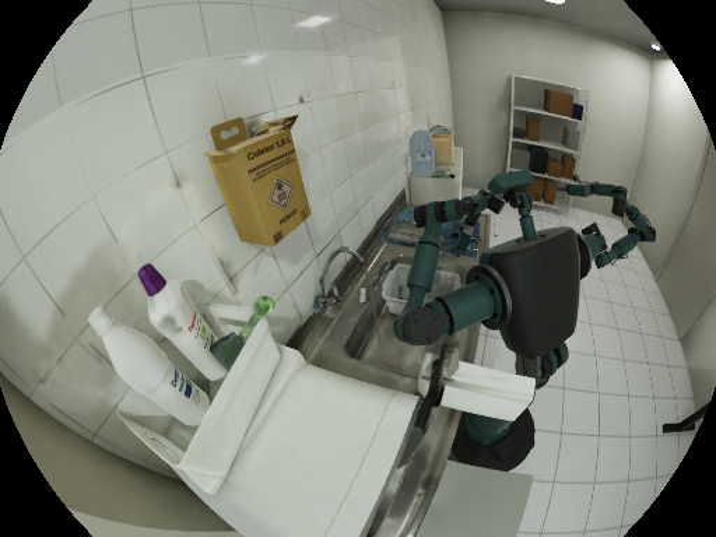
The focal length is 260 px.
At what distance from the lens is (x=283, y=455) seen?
0.290 metres

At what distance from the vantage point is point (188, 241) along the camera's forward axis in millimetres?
422

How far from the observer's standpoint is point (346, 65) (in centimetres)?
74.3

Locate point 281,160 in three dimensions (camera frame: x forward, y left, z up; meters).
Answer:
(0.463, 0.149, 0.212)

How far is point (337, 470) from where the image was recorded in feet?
0.873

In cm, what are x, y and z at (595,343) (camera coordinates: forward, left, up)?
(141.5, -191.4, -60.4)

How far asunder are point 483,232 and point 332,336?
2.993 feet

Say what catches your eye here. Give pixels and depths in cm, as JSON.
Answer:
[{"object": "white container", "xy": [280, 378], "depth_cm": 38.5}, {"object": "white detergent bottle", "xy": [123, 348], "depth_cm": 21.9}, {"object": "water jug", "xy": [421, 148], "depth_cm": 140.2}, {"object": "large white box", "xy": [306, 444], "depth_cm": 30.2}]

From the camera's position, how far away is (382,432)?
0.989 ft

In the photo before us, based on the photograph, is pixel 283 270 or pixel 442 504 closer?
pixel 442 504

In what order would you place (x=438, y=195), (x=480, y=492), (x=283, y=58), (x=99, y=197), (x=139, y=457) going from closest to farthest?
(x=99, y=197)
(x=139, y=457)
(x=480, y=492)
(x=283, y=58)
(x=438, y=195)

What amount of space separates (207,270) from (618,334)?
2.779 metres

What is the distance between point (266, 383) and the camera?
37.2cm

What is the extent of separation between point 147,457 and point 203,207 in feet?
1.887

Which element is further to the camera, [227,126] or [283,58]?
[283,58]

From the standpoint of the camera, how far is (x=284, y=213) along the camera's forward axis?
0.504 metres

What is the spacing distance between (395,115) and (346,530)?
152.6 centimetres

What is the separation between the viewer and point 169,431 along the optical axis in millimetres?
304
